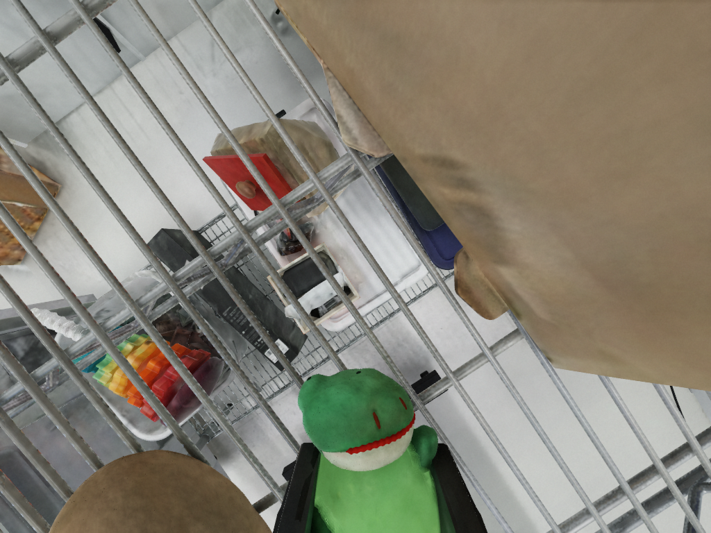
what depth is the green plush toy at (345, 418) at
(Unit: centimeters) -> About 6.9 centimeters from the camera.
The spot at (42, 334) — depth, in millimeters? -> 106 millimeters from the camera.
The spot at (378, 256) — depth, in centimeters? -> 52.1 centimeters or so.
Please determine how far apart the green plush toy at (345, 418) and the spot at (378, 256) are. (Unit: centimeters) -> Estimated: 46.0 centimeters.
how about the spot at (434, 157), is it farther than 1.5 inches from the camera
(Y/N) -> Y
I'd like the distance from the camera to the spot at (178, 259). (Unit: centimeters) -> I'd estimate 56.5 centimeters.
